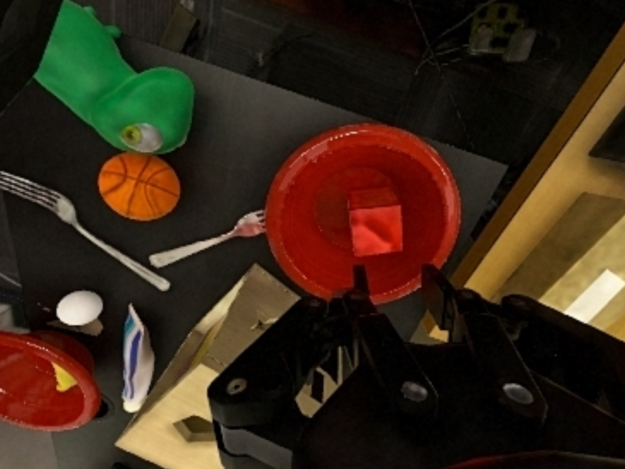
[request] Which would the camera see as farther away: the green toy at (x=89, y=79) or the silver fork at (x=160, y=259)?
[reply] the silver fork
[request] How far apart are the green toy at (x=89, y=79) and the red block at (x=379, y=228) in real space, point to point? No need to be exact.
[reply] roughly 10 inches
[request] From this vantage point, how far off is the red bowl at (x=26, y=384)? No need to be exact.
[reply] roughly 17 inches
